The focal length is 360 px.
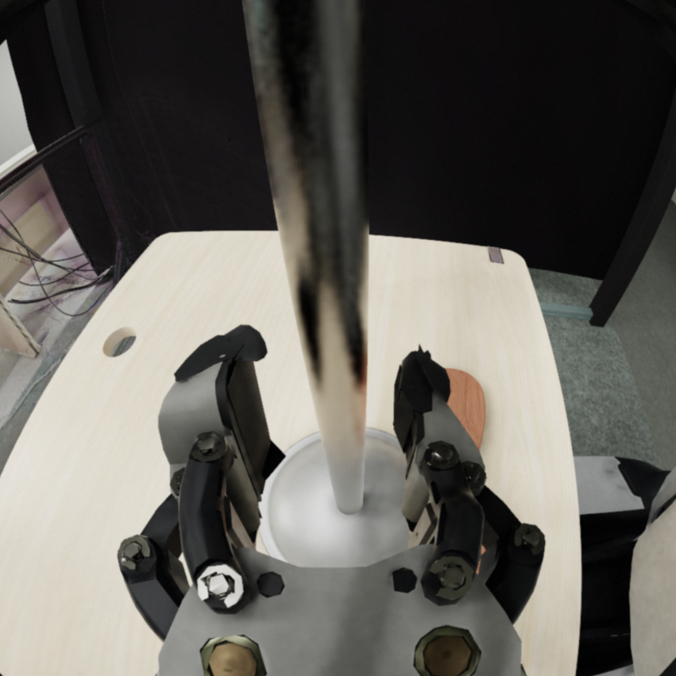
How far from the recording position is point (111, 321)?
425mm

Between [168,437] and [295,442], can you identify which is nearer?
[168,437]

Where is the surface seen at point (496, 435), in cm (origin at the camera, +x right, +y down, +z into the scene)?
(14.4, 8.8, 29.5)

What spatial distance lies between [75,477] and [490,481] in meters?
0.397

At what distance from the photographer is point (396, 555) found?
2.44 inches

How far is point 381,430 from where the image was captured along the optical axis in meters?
0.308

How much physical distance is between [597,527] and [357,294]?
75.1cm

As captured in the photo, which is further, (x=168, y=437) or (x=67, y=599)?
(x=67, y=599)

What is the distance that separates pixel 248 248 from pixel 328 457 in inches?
16.62

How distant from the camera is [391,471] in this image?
268mm

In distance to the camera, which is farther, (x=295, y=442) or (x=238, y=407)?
(x=295, y=442)

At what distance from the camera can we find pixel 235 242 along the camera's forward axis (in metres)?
0.525

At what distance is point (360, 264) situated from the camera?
77 mm

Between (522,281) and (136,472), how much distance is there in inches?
19.91

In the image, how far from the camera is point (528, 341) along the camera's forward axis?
366 mm

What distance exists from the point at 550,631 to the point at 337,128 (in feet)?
1.079

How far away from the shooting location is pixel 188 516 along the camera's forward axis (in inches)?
2.38

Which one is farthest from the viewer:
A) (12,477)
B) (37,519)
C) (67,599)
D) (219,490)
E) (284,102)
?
(12,477)

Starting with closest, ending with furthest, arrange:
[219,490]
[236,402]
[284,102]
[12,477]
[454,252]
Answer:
[284,102] → [219,490] → [236,402] → [12,477] → [454,252]

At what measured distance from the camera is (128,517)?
0.253m

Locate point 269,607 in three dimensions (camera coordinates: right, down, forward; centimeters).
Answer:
(-1.3, 5.1, 5.3)

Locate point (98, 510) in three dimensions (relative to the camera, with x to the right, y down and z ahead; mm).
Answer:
(-225, 161, 255)

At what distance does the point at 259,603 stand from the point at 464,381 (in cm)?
30.7
